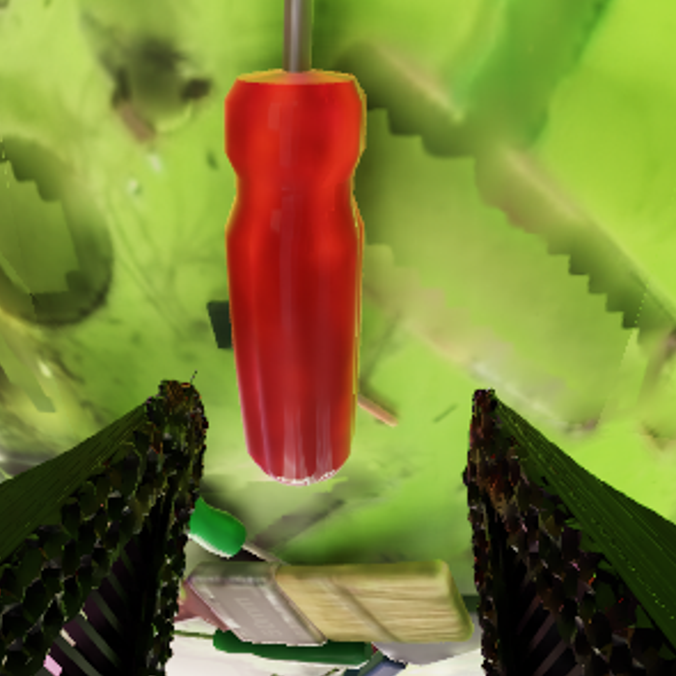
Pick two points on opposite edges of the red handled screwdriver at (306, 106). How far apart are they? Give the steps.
Physical size ≈ 2.8 cm
Edge pixels: (224, 106), (366, 106)
Apparent size = 366 − 224 = 142 px
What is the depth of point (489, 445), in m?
0.08
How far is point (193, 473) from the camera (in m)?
0.09
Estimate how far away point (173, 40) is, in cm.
11.1
